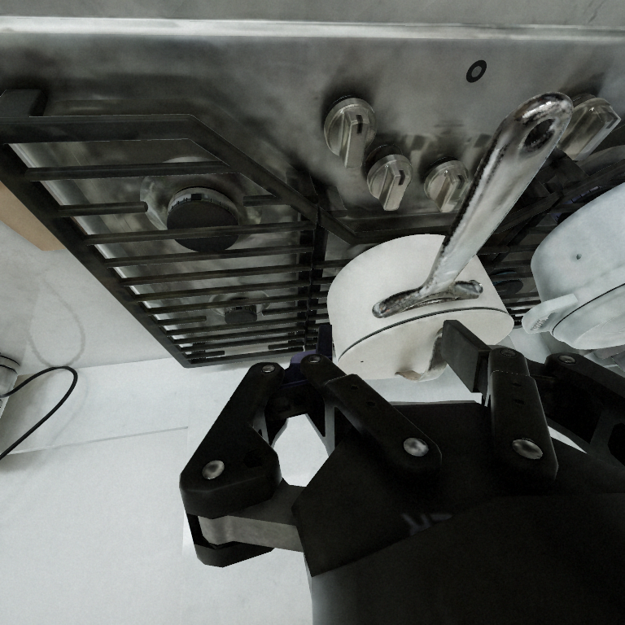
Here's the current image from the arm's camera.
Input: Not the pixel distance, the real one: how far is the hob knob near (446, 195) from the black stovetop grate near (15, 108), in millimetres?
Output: 350 mm
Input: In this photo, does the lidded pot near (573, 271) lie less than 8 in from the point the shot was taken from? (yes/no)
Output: no
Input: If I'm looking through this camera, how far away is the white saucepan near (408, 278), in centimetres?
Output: 29.2 cm
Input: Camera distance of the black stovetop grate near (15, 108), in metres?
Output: 0.196 m
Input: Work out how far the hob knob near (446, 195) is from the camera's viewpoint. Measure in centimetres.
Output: 30.6 cm
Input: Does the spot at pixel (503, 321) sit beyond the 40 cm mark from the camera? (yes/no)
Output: no
